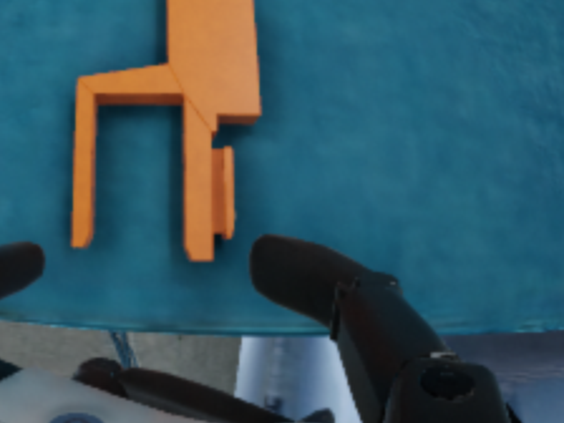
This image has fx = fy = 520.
The feed bar @ (225, 23) or the spot at (300, 270), which one's closer?
the spot at (300, 270)
Let me know whether the spot at (109, 167) is farther from the camera than 100 mm. True or false?
true
Work out how far the spot at (152, 109) is from the camera's viewpoint. [mm]
177 mm
At what distance from the camera does the spot at (414, 215) appear (mm)?
197 mm
How distant is the feed bar @ (225, 23) from the spot at (132, 6) (mm)?
38 mm
